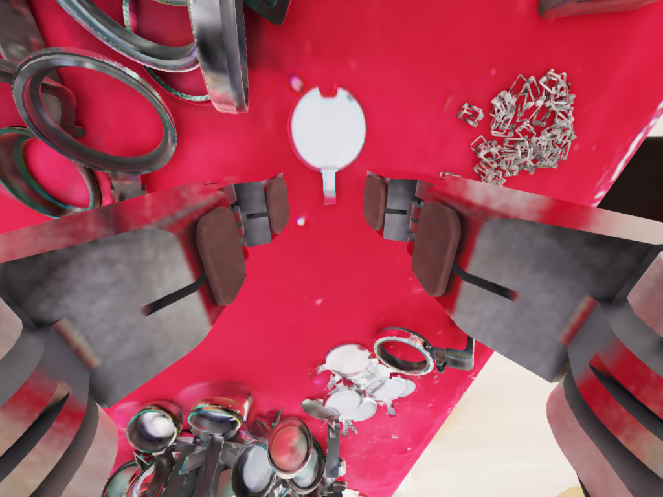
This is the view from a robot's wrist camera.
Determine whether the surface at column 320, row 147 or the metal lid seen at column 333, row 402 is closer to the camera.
the surface at column 320, row 147

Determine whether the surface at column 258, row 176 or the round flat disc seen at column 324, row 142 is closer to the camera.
the surface at column 258, row 176

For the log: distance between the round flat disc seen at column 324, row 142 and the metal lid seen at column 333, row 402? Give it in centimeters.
roughly 33.3 centimeters

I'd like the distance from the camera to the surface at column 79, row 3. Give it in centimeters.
roughly 10.5 centimeters

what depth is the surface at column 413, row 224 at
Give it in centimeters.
roughly 9.9 centimeters

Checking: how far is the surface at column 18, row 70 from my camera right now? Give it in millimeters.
roughly 102 millimeters

